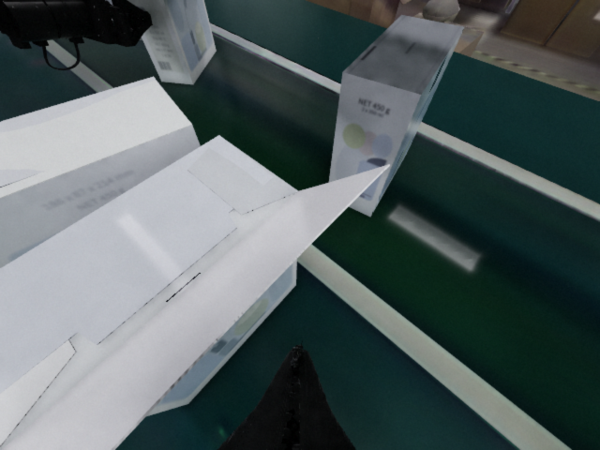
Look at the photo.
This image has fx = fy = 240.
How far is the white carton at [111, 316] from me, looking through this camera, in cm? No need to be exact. Estimated at 12 cm.
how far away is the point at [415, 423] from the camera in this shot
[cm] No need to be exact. About 27 cm.
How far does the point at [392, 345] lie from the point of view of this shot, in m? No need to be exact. About 0.31 m.
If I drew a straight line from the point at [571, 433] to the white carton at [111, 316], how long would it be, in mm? Estimated: 470 mm.
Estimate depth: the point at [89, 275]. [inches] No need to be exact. Approximately 5 in.
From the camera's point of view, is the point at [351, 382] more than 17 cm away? yes
